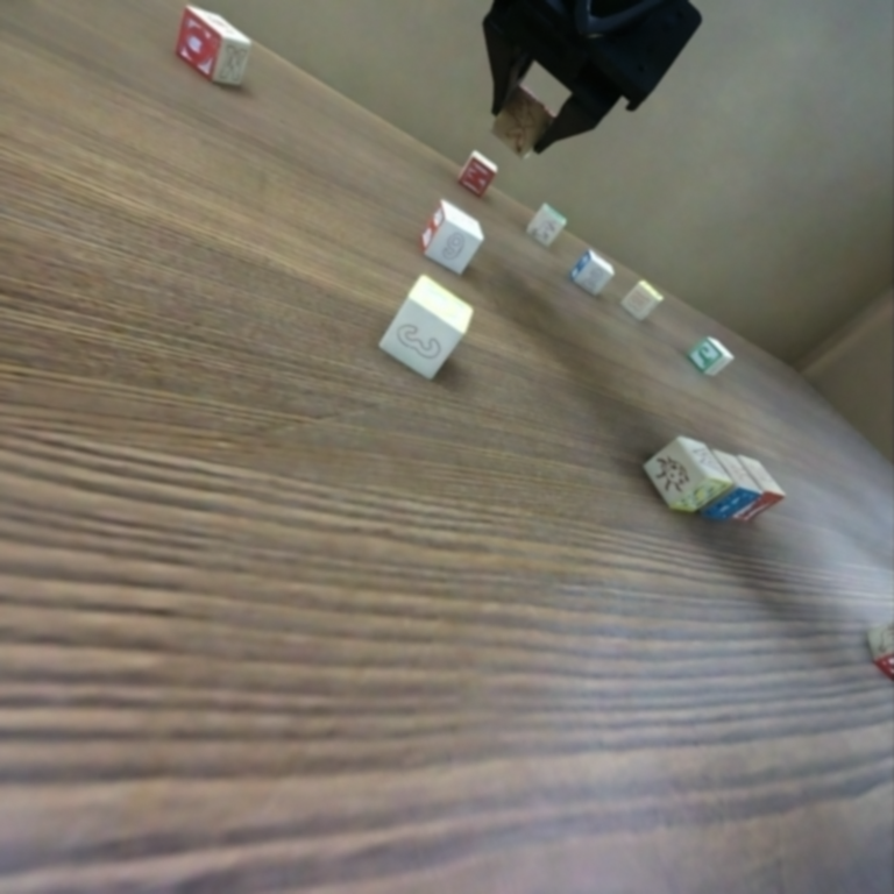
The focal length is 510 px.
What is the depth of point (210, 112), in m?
0.310
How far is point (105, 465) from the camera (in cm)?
13.1
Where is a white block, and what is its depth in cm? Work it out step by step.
Location: (212, 40)
Opposite edges: (203, 76), (220, 17)
Size in pixels = √((220 - 203)² + (76 - 17)²) = 61 px
True size ≈ 4.2 cm
Depth = focal length · true size / size in pixels = 510 · 4.2 / 61 = 35.1 cm
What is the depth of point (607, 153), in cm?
63.4
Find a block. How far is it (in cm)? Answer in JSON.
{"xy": [439, 325], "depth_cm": 22.8}
